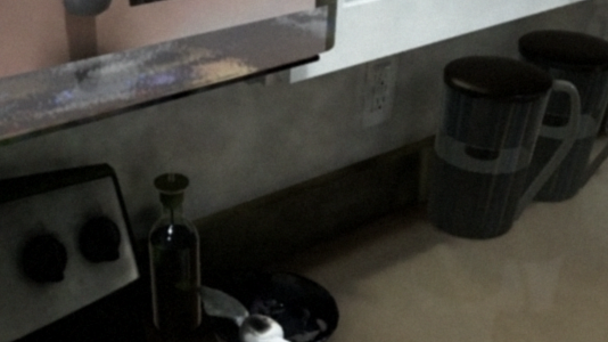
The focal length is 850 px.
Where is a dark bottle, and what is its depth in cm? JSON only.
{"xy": [178, 295], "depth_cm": 112.3}
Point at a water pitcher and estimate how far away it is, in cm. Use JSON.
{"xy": [482, 171], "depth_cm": 130.6}
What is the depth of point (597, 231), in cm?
142.2
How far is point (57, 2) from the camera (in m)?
0.508
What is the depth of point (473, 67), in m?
1.294
